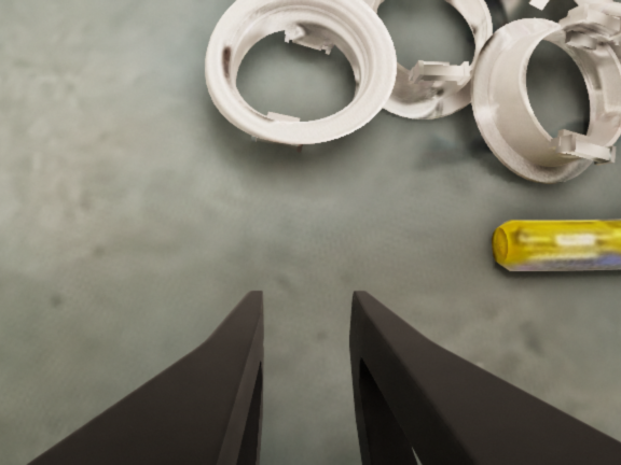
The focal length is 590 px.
range to the white housing at pixel [500, 81] (inches) = 8.4
range to the yellow screwdriver at pixel [514, 251] (inches) = 8.4
range to the point at [557, 357] (inches) = 8.7
range to the point at [11, 216] (inches) = 8.0
range to the point at [413, 205] (inches) = 8.8
range to the point at [569, 47] (inches) = 8.9
the point at [247, 245] depth value (inches) = 8.4
distance camera to the point at [406, 410] (inches) = 3.1
